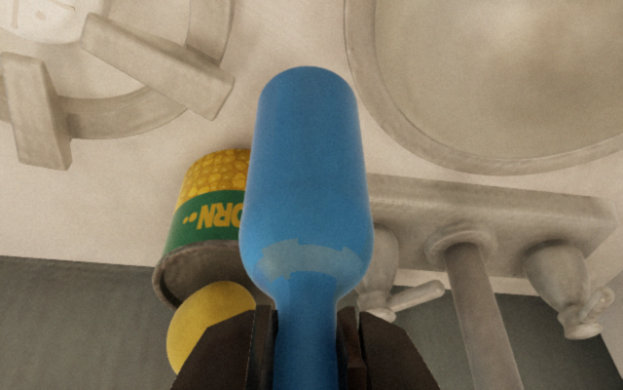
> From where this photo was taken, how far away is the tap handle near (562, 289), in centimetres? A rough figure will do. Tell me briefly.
Roughly 21 cm.
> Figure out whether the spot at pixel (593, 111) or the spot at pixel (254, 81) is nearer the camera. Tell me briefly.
That's the spot at pixel (254, 81).
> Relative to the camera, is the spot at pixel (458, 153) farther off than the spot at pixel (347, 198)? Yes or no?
yes
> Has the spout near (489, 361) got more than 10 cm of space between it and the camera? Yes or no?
yes
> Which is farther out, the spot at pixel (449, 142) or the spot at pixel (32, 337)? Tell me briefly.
Probably the spot at pixel (32, 337).
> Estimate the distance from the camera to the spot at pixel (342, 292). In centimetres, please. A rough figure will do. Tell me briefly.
It's 9 cm away.
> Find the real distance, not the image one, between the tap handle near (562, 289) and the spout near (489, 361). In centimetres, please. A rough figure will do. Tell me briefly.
I get 6 cm.
